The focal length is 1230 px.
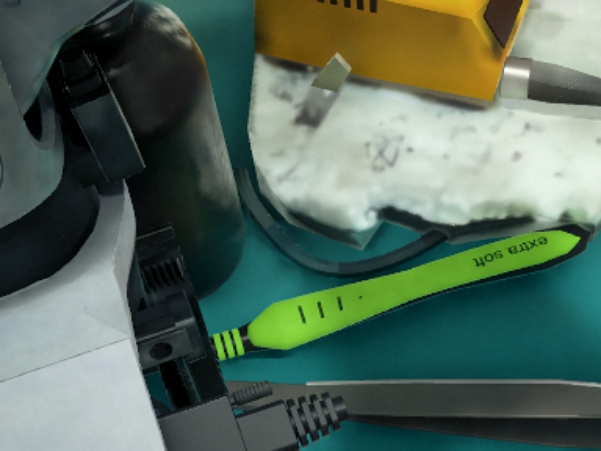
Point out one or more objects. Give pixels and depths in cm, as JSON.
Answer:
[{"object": "dark grey cord", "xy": [301, 259], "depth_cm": 42.4}]

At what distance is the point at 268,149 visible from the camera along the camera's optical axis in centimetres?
44.5

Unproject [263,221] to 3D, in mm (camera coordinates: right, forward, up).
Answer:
(-13, 435, 1)

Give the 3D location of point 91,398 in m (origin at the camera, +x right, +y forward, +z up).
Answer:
(-0.042, 0.248, -0.035)

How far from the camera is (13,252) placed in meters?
0.26

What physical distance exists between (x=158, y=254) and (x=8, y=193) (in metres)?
0.08

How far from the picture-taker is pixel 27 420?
247mm

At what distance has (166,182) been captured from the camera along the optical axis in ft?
1.20

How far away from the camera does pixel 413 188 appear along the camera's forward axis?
0.43 metres

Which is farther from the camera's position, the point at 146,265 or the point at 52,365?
the point at 146,265

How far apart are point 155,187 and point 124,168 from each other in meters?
0.09

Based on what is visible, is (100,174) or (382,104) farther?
(382,104)

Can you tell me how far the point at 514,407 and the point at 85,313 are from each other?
0.528 ft

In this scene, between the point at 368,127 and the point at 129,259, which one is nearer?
the point at 129,259

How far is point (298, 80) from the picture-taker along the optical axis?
0.46 m

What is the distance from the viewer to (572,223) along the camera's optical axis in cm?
41.8

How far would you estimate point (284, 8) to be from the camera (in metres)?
0.45

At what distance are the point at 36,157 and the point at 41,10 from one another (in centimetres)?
3.4
